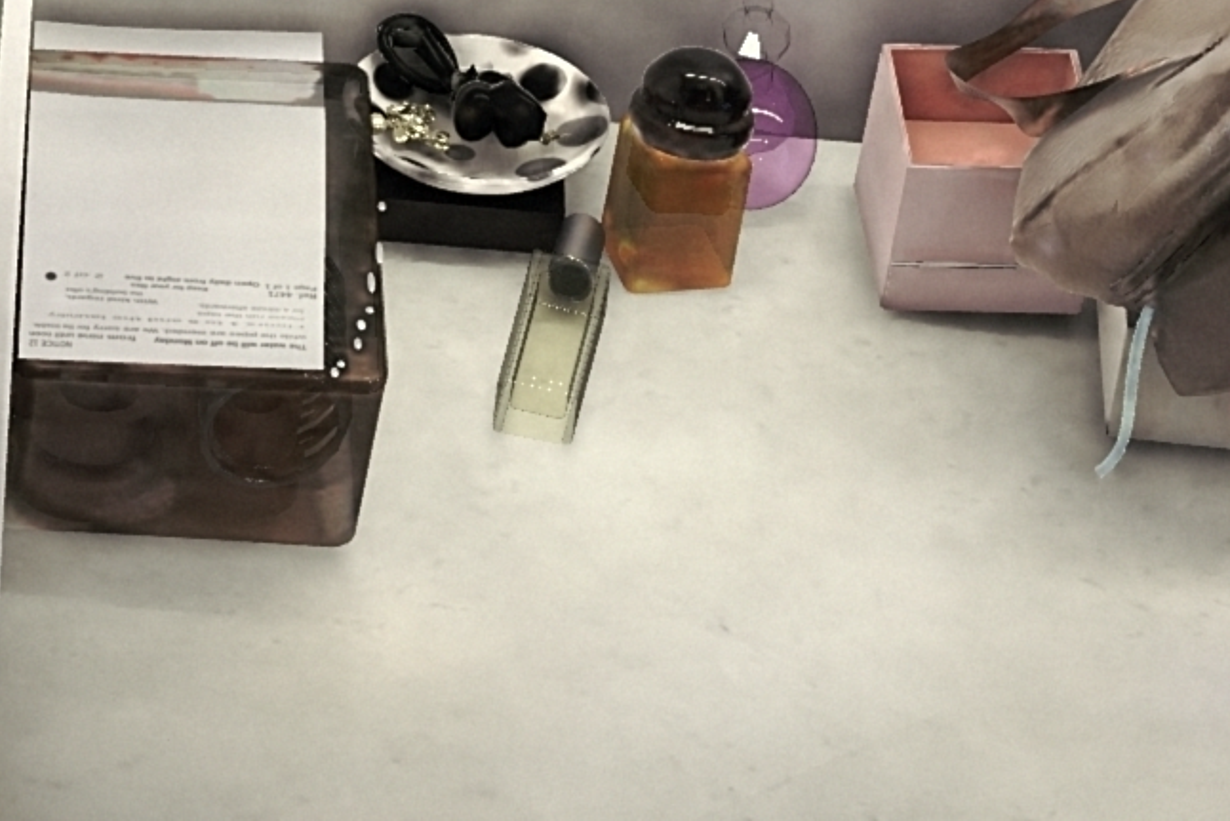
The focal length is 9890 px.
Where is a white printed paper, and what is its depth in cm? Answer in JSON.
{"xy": [183, 229], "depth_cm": 347.2}
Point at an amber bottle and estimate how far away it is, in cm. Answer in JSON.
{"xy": [692, 248], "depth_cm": 358.8}
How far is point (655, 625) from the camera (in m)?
3.425
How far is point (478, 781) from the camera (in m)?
3.341
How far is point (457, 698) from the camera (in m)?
3.379
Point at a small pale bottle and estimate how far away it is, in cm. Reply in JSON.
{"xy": [543, 320], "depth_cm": 352.9}
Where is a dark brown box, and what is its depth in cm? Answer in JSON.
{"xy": [259, 454], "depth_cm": 341.6}
